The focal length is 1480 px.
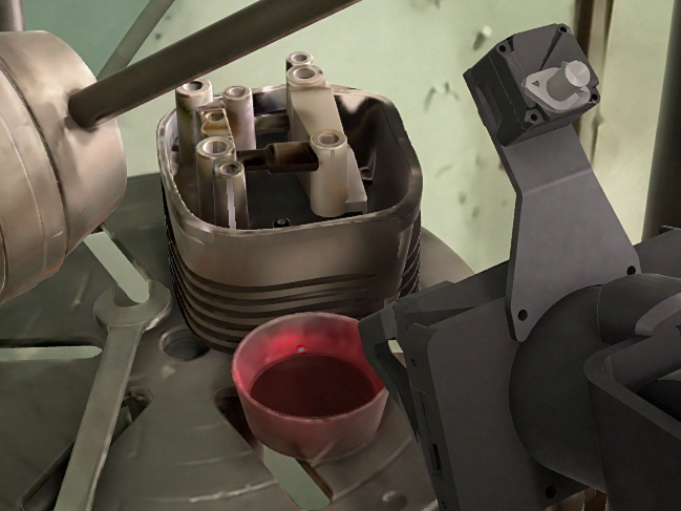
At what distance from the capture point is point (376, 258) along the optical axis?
611 mm

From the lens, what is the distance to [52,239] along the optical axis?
1.187 ft

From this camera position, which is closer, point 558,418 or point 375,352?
point 558,418

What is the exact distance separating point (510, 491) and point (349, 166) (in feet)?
0.805

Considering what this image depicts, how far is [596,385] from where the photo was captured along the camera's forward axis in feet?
1.208

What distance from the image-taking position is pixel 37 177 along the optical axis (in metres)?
0.351

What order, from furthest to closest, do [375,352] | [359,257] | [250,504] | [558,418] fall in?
[359,257], [250,504], [375,352], [558,418]

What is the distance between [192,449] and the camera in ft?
1.927

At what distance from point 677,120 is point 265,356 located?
0.848 ft

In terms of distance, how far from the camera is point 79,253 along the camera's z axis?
69.4cm

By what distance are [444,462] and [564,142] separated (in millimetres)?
98

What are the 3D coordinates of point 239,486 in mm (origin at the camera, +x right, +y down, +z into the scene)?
(-39, 89, 571)

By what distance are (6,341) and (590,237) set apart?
0.309 metres

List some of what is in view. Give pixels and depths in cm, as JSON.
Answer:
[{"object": "grey metal wrench", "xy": [100, 422], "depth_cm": 59.1}, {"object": "red cup", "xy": [291, 370], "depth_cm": 61.2}]

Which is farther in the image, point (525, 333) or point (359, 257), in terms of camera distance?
point (359, 257)

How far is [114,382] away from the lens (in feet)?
2.001

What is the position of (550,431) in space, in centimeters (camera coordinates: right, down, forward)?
(5.8, 4.9, 41.2)

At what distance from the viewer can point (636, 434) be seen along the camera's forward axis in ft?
1.180
